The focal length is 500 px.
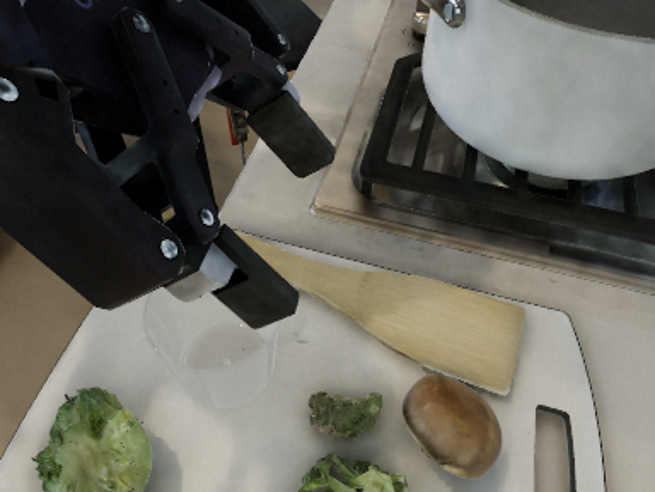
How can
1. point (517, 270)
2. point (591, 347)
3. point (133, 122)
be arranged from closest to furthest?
point (133, 122)
point (591, 347)
point (517, 270)

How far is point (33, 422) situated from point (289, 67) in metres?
0.668

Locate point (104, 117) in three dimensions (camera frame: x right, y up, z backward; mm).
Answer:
(-63, 37, -138)

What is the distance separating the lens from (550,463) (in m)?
0.279

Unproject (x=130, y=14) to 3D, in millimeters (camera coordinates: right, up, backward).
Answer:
(-54, 64, -134)

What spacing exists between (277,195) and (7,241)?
57.86 inches

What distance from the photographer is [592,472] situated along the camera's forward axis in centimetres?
26.7

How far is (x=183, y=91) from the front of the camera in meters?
0.152

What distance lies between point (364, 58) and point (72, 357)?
394 millimetres

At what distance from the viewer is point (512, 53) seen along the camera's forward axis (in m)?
0.279

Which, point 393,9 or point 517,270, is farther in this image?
point 393,9

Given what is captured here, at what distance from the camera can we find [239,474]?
25.6cm

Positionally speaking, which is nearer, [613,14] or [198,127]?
[613,14]

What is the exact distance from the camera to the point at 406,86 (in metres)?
0.408

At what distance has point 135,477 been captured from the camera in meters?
0.219

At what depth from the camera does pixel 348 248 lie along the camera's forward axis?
0.363 meters

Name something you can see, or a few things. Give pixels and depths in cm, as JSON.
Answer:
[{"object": "hob grate", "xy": [417, 180], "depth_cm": 34.4}, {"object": "wooden spatula", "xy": [454, 325], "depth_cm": 30.9}, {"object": "small broccoli floret", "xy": [360, 412], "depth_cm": 25.6}, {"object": "brown mushroom", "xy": [463, 433], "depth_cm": 23.2}]

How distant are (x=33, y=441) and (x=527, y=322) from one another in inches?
11.65
